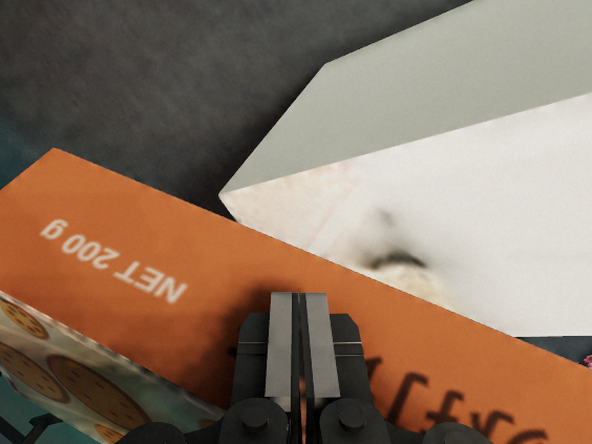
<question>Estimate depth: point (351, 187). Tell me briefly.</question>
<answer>About 210 mm from the camera.</answer>
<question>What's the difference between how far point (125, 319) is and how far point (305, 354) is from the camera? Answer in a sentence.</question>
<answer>It's 35 mm farther away.</answer>
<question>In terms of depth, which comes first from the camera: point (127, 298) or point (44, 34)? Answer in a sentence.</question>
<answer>Point (127, 298) is closer.</answer>
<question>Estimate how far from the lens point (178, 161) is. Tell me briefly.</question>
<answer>Roughly 422 mm.</answer>
